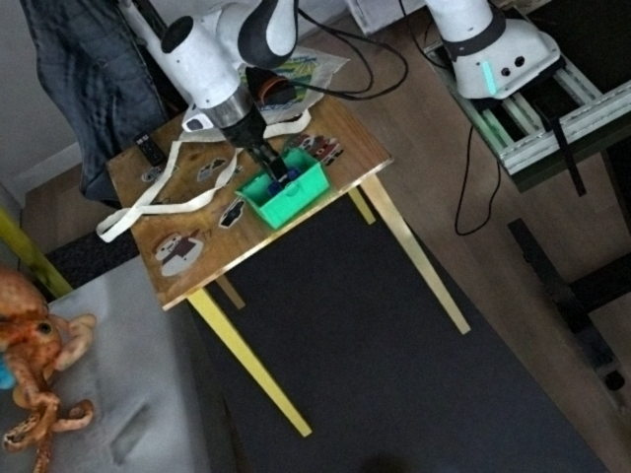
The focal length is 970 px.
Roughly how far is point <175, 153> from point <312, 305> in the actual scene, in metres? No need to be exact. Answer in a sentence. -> The distance from point <175, 153> to point <312, 305> is 0.5 metres.
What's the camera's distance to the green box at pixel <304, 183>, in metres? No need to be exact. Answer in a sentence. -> The estimated depth of the green box at pixel <304, 183> from the camera is 1.7 metres.
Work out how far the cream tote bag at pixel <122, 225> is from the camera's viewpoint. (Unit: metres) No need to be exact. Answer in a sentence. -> Along the camera's viewing axis, the cream tote bag at pixel <122, 225> is 2.0 metres out.
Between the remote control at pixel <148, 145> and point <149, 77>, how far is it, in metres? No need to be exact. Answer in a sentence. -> The estimated distance from the remote control at pixel <148, 145> to point <149, 77> is 0.2 metres.
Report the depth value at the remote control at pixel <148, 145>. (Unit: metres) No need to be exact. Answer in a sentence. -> In camera coordinates, the remote control at pixel <148, 145> has a depth of 2.1 metres.
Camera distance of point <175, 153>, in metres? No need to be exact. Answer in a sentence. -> The camera's distance to point <175, 153> comes out to 2.1 metres.
